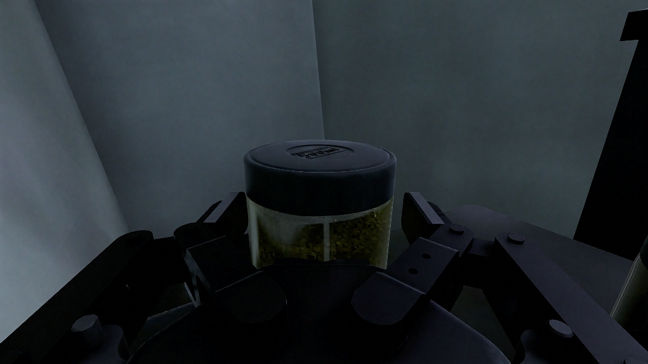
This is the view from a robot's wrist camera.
Prompt: dist pixel (x=407, y=4) to pixel (x=161, y=14)?
Options: 4104 millimeters | 2106 millimeters | 1081 millimeters
Response: 1081 millimeters

Prompt: Depth of pixel (x=584, y=261) from the viewer?
Options: 1741 millimeters | 910 millimeters | 475 millimeters | 248 millimeters
Response: 248 millimeters

Prompt: Along the viewing direction, how far away is pixel (x=407, y=4)?
Options: 1580 millimeters | 1047 millimeters | 3602 millimeters | 2386 millimeters
Response: 1047 millimeters

Prompt: Can you tell if pixel (x=56, y=8) is closer to the camera than pixel (x=428, y=308)?
Options: Yes | No
Response: No

